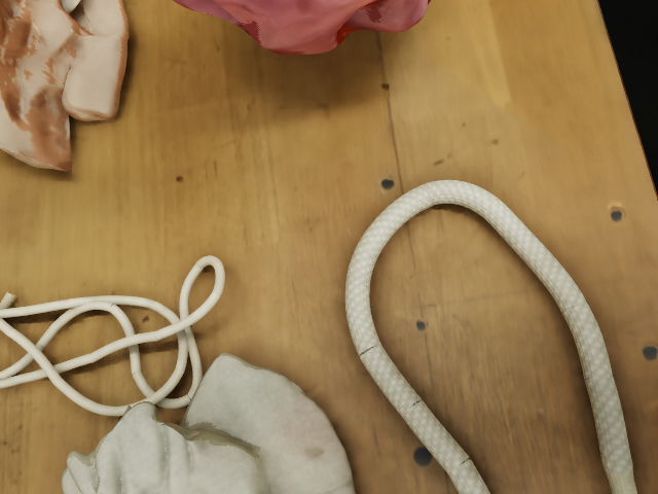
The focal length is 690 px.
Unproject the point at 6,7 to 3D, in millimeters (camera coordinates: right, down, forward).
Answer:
(-201, -149, 429)

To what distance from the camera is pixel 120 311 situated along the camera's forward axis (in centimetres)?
39.8

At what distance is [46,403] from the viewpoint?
39.5cm

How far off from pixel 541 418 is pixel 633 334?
6.8 centimetres

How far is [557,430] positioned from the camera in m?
0.35

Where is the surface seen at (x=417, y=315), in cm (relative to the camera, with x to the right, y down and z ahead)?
(5.0, 3.8, 38.6)

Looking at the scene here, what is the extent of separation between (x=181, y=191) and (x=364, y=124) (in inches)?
4.86

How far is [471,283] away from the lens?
38.9 centimetres

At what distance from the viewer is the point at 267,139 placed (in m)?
0.44

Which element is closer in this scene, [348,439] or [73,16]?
[348,439]

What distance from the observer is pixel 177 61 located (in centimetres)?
47.2

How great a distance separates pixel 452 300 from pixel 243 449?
140 millimetres

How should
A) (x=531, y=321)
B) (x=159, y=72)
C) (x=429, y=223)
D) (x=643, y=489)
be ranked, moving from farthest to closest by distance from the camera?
(x=159, y=72) > (x=429, y=223) > (x=531, y=321) > (x=643, y=489)

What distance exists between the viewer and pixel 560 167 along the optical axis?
0.41m

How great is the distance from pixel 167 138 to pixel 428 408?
23.9 centimetres

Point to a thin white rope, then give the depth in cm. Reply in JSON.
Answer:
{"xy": [189, 344], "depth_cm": 39.2}

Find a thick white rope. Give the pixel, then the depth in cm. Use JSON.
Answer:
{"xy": [417, 203], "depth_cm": 39.7}

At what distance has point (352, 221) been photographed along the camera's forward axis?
412 millimetres

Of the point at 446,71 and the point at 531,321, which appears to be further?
the point at 446,71
